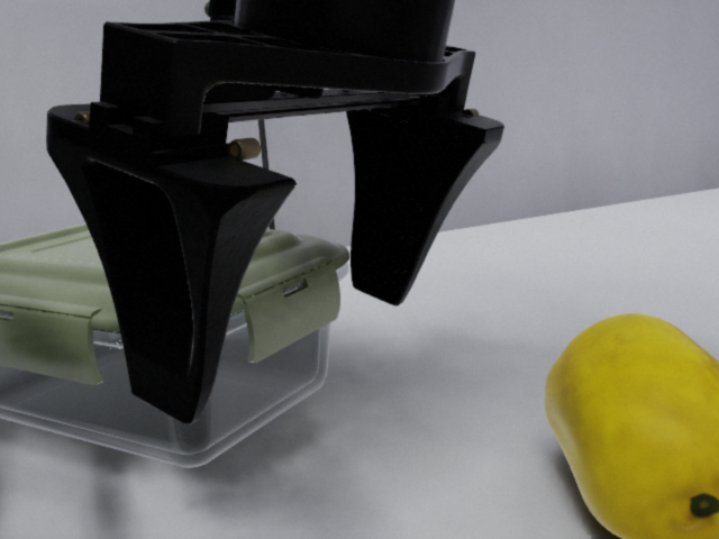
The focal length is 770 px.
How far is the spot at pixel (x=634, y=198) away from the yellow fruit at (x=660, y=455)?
Roughly 0.515 m.
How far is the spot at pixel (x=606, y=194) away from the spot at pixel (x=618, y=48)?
Roughly 0.115 m.
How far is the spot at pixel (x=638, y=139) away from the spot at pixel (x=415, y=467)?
Roughly 0.484 m.
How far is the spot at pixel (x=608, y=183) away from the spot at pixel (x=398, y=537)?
Roughly 0.492 m.
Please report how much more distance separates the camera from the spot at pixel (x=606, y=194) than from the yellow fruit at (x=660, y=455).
Estimated 0.465 m.
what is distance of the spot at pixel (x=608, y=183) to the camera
Estimated at 0.623 m.
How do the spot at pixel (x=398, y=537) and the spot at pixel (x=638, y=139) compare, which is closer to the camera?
That would be the spot at pixel (x=398, y=537).
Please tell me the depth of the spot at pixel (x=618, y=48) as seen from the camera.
It's about 0.600 m away.
